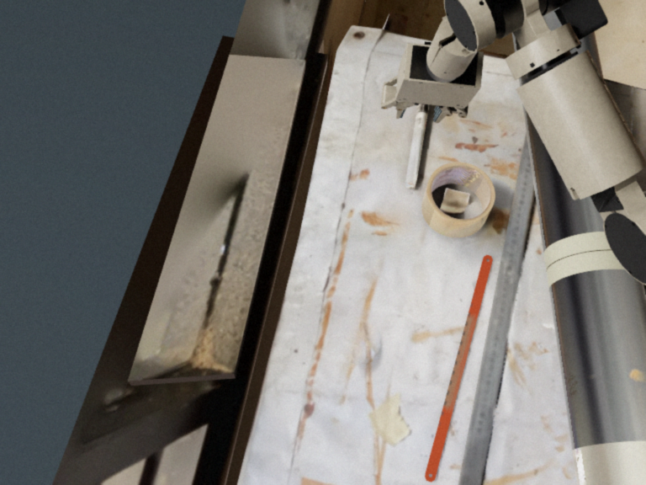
Q1. Determine whether the beige masking tape roll at (486, 194) is positioned at a distance of less than 0.6 m from the camera.
a: Yes
b: No
A1. b

Q2. Estimate the true distance between the steel ruler at (495, 338) and the orange hacksaw blade at (461, 359).
a: 0.015 m
b: 0.023 m
c: 0.052 m
d: 0.034 m
A2. c

Q3. Could you estimate how far the orange hacksaw blade at (461, 359) is from the camera?
a: 2.018 m
b: 0.949 m
A3. b

